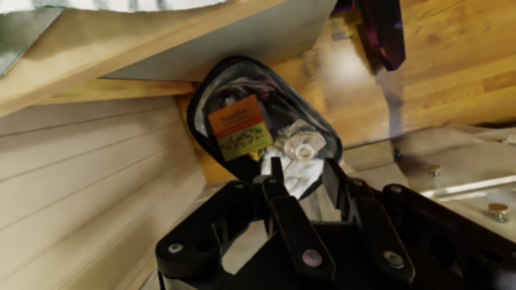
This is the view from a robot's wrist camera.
- How far sideways must you move the gripper to be aligned with the spot at (x=121, y=76)? Report lengths in centimetres. Use signs: + is left.
= +28.6
- In 3D, how far are the fingertips from the spot at (x=240, y=39)? Report lengths in centimetres.
= 31.7
- how far ahead along the gripper direction is the spot at (x=121, y=76)
Report lengths in centimetres.
= 24.4
- Compute the lateral displacement of the spot at (x=241, y=129) from the center of the fingertips. Report lengths in centimetres. Use signs: + is left.
= +8.2
- How much more forward travel do the fingers need to be level with the spot at (x=241, y=129)? Report lengths in centimetres.
= 31.3
- From the wrist camera's point of view, how high or low is the spot at (x=121, y=76) relative to the gripper's aim? Report lengths in centimetres. Positive means up.
= +5.7
